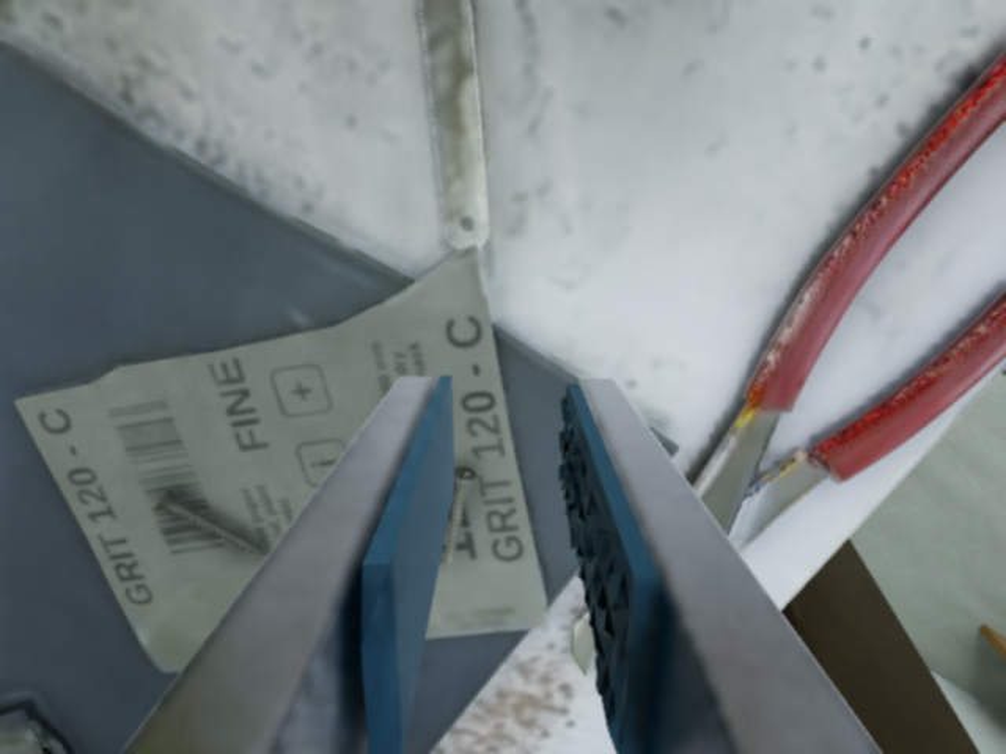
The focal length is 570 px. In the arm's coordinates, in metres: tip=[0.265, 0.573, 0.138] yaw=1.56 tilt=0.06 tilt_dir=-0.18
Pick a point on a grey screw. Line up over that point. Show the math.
Grey screw: pixel (459, 500)
Where the gripper would land: (510, 320)
Offset right in the image ≈ -0.015 m
Offset up in the image ≈ -0.055 m
Image right, in the arm's axes = (cos(yaw), sin(yaw)) = (cos(1.56), sin(1.56)) = (0.011, 1.000)
Image up, in the arm's axes = (-sin(yaw), cos(yaw)) = (-1.000, 0.011)
Move = offset right * image right + offset up * image up = -0.015 * (0.011, 1.000) + (-0.055) * (-1.000, 0.011) = (0.055, -0.016) m
Target = tip + move = (0.265, 0.573) + (0.055, -0.016) = (0.320, 0.557) m
Distance to move = sqrt(0.055^2 + (-0.016)^2) = 0.057 m
Lined up to begin with (within 0.02 m)? 0.057 >= 0.02, so no
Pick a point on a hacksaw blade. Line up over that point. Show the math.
Hacksaw blade: pixel (456, 102)
Where the gripper would land: (510, 320)
Offset right in the image ≈ -0.015 m
Offset up in the image ≈ 0.059 m
Image right, in the arm's axes = (cos(yaw), sin(yaw)) = (cos(1.56), sin(1.56)) = (0.011, 1.000)
Image up, in the arm's axes = (-sin(yaw), cos(yaw)) = (-1.000, 0.011)
Move = offset right * image right + offset up * image up = -0.015 * (0.011, 1.000) + 0.059 * (-1.000, 0.011) = (-0.059, -0.014) m
Target = tip + move = (0.265, 0.573) + (-0.059, -0.014) = (0.206, 0.559) m
Distance to move = sqrt((-0.059)^2 + (-0.014)^2) = 0.061 m
Lined up to begin with (within 0.02 m)? 0.061 >= 0.02, so no
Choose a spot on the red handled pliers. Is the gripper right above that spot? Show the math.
Red handled pliers: pixel (887, 226)
Where the gripper would land: (510, 320)
Offset right in the image ≈ 0.097 m
Offset up in the image ≈ 0.029 m
Image right, in the arm's axes = (cos(yaw), sin(yaw)) = (cos(1.56), sin(1.56)) = (0.011, 1.000)
Image up, in the arm's axes = (-sin(yaw), cos(yaw)) = (-1.000, 0.011)
Move = offset right * image right + offset up * image up = 0.097 * (0.011, 1.000) + 0.029 * (-1.000, 0.011) = (-0.028, 0.097) m
Target = tip + move = (0.265, 0.573) + (-0.028, 0.097) = (0.237, 0.670) m
Distance to move = sqrt((-0.028)^2 + 0.097^2) = 0.101 m
Lined up (within 0.02 m)? 0.101 >= 0.02, so no
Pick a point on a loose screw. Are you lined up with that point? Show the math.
Loose screw: pixel (184, 511)
Where the gripper would land: (510, 320)
Offset right in the image ≈ -0.103 m
Offset up in the image ≈ -0.061 m
Image right, in the arm's axes = (cos(yaw), sin(yaw)) = (cos(1.56), sin(1.56)) = (0.011, 1.000)
Image up, in the arm's axes = (-sin(yaw), cos(yaw)) = (-1.000, 0.011)
Move = offset right * image right + offset up * image up = -0.103 * (0.011, 1.000) + (-0.061) * (-1.000, 0.011) = (0.060, -0.104) m
Target = tip + move = (0.265, 0.573) + (0.060, -0.104) = (0.325, 0.469) m
Distance to move = sqrt(0.060^2 + (-0.104)^2) = 0.120 m
Lined up (within 0.02 m)? 0.120 >= 0.02, so no
